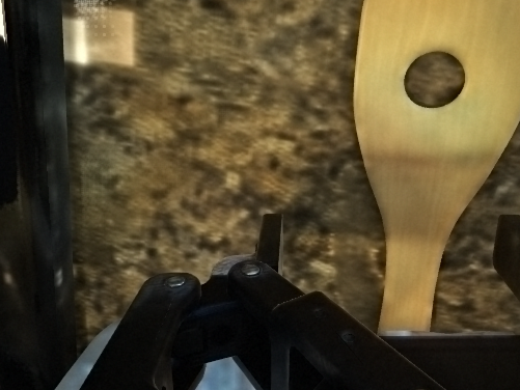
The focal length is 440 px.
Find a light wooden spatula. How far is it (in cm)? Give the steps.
Location: (446, 162)
Edges: (356, 129), (504, 150)
Size in the image = √((504 − 356)² + (150 − 129)²) = 149 px
Actual size ≈ 5.5 cm
Depth = focal length × actual size / size in the image = 440 × 5.5 / 149 = 16.2 cm
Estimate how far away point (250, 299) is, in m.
0.104
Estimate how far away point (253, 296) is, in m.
0.104
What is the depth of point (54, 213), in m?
0.163
